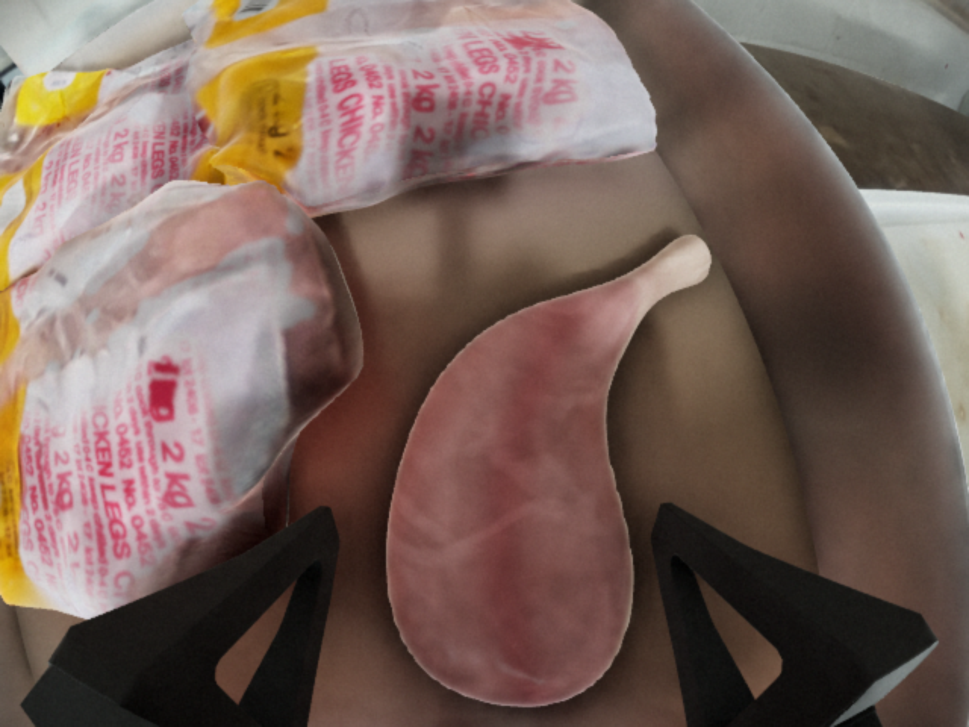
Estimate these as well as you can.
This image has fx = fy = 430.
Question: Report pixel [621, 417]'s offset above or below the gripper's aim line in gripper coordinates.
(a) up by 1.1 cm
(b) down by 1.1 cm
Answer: a

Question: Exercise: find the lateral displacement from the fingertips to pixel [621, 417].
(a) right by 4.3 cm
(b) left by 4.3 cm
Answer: a

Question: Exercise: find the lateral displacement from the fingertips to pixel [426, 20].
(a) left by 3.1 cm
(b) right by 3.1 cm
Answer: a

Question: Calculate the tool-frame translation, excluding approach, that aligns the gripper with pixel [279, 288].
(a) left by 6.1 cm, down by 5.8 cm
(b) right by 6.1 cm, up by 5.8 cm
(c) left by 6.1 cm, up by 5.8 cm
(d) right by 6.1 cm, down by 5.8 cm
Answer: c

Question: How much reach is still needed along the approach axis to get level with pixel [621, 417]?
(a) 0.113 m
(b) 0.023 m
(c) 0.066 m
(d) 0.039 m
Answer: d

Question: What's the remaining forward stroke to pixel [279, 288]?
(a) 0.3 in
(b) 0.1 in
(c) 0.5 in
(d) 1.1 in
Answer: d

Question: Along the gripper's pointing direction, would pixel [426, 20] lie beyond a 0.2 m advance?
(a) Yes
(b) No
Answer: b

